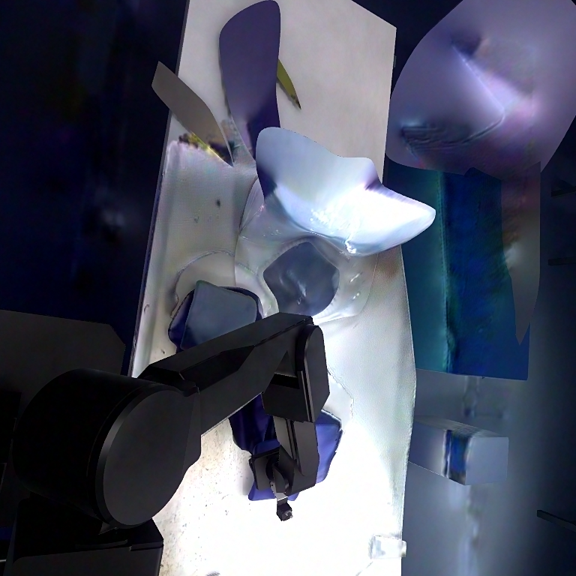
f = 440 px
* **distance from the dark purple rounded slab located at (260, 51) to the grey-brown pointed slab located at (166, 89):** 279 millimeters.
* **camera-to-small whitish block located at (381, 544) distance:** 1269 millimeters.
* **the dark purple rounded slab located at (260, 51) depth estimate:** 1121 millimeters.
